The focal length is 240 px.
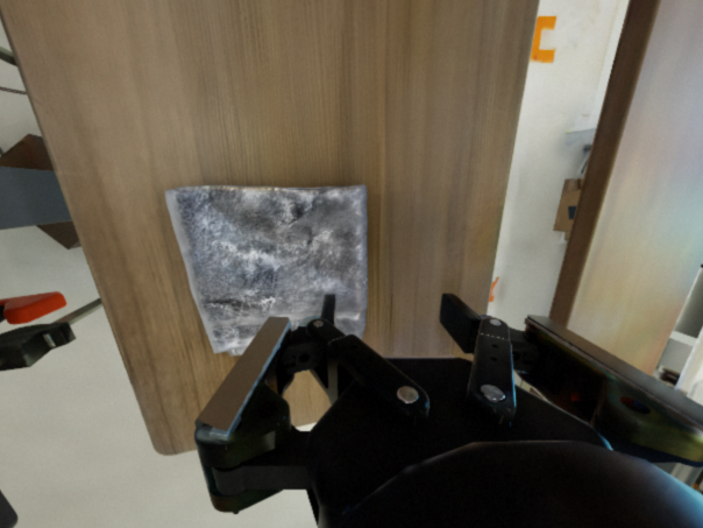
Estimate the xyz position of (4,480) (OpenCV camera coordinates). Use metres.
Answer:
(-1.417, 0.885, 0.900)

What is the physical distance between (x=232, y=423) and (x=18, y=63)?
303mm

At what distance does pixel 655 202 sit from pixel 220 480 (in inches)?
12.12

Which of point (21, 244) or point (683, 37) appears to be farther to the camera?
point (21, 244)

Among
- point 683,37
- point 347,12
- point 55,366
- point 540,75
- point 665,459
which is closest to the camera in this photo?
point 665,459

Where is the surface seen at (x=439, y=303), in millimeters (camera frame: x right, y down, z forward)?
(117, 55, 321)

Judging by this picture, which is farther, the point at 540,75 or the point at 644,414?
the point at 540,75

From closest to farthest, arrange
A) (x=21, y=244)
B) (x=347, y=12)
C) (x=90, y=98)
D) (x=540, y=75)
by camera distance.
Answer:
(x=90, y=98) < (x=347, y=12) < (x=21, y=244) < (x=540, y=75)

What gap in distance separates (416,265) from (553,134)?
1.303 metres

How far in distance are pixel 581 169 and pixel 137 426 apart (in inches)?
93.00

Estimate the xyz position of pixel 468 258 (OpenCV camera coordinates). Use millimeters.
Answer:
(151, -6, 313)

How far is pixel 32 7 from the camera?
16.5 centimetres

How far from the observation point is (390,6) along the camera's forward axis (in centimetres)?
22.1

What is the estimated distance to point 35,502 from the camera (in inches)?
37.56

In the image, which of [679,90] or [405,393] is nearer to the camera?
[405,393]

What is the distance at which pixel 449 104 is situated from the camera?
256 mm

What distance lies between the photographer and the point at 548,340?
0.342 ft

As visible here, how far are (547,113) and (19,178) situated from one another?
1603 mm

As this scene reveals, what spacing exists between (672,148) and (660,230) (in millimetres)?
61

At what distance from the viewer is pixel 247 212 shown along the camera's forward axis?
0.210m

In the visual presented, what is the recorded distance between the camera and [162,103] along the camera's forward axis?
196 mm

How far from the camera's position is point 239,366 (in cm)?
7.8

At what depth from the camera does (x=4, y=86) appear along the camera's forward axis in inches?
25.37
